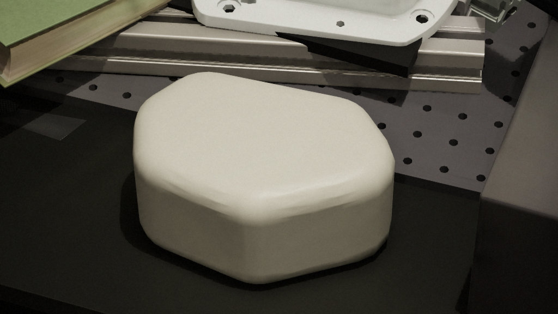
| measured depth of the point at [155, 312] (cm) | 116.1 |
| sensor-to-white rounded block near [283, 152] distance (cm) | 113.3 |
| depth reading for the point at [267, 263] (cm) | 114.8 |
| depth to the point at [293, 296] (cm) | 116.7 |
